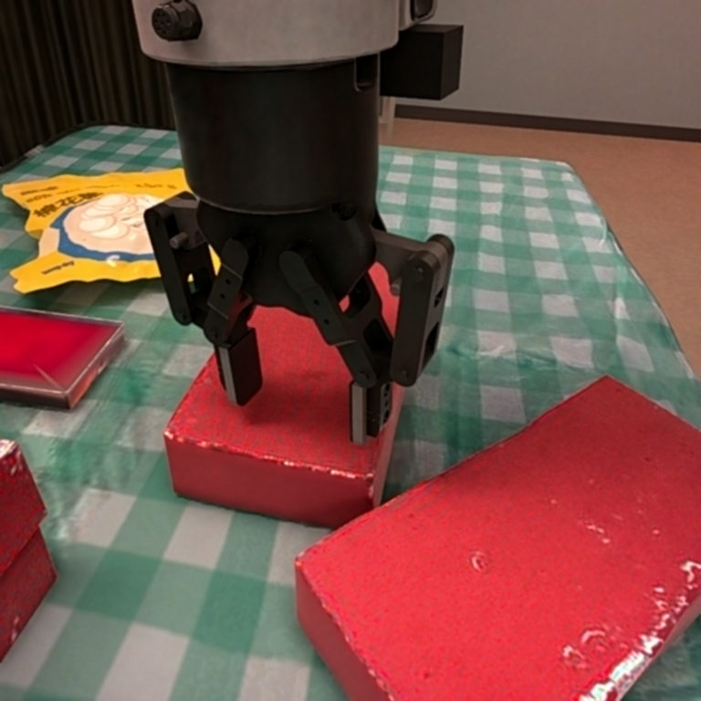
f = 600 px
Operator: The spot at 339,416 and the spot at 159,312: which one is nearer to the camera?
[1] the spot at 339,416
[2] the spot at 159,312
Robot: 1
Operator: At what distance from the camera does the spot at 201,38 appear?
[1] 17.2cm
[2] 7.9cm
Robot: 1
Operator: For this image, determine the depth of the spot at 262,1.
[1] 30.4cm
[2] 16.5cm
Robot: 2
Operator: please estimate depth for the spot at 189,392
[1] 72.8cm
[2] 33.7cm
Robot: 2
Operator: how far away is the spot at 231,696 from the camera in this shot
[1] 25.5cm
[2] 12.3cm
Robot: 1
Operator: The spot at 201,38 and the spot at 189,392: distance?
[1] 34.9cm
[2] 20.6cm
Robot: 2
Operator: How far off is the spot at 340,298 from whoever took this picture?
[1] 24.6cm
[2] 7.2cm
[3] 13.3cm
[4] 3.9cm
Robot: 1
